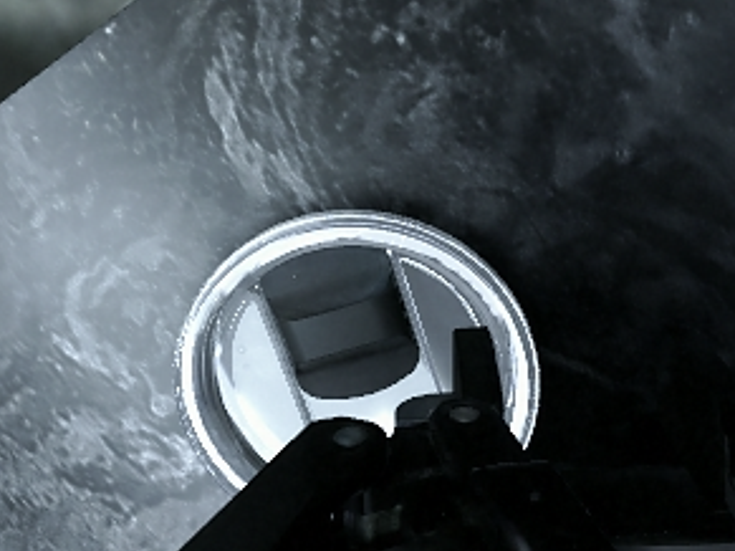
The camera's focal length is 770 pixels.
<question>Pick the farther one: the spot at pixel 551,157 or the spot at pixel 342,466.
a) the spot at pixel 551,157
b) the spot at pixel 342,466</question>
<answer>a) the spot at pixel 551,157</answer>
<question>Pick the farther one: the spot at pixel 362,516 or the spot at pixel 524,494.
a) the spot at pixel 362,516
b) the spot at pixel 524,494</question>
<answer>a) the spot at pixel 362,516</answer>
<question>Pick the farther one: the spot at pixel 268,506 or the spot at pixel 390,203.
a) the spot at pixel 390,203
b) the spot at pixel 268,506</question>
<answer>a) the spot at pixel 390,203</answer>
<question>Based on this photo, what's the distance between the spot at pixel 405,147 and the spot at pixel 268,506?
a) 21 cm
b) 11 cm
c) 5 cm
d) 3 cm</question>
<answer>b) 11 cm</answer>
<question>Tell me how far into the scene the spot at pixel 405,147 sits, measured from the camera.
a) 19 cm
b) 31 cm</question>
<answer>a) 19 cm</answer>
